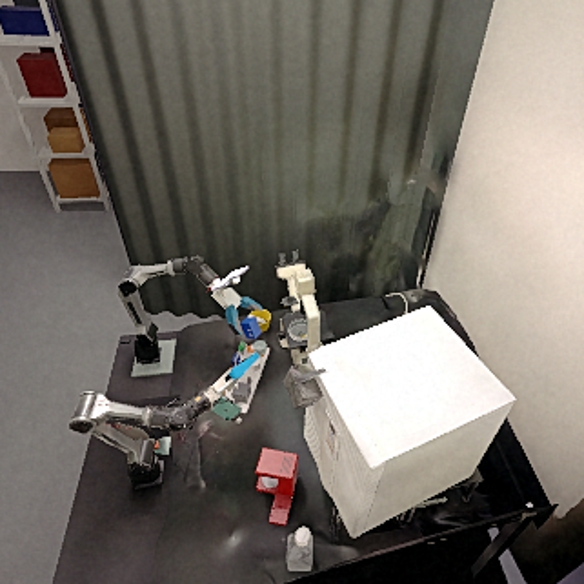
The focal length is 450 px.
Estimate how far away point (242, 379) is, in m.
1.86
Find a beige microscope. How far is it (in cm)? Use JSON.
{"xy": [317, 328], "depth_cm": 168.1}
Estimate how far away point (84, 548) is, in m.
1.37
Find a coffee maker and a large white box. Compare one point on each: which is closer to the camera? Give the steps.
Coffee maker: pixel (270, 468), depth: about 144.8 cm
Large white box: pixel (364, 435), depth: about 102.6 cm
Depths: 102.6 < 144.8
Answer: large white box
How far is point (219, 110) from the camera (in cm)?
215.7
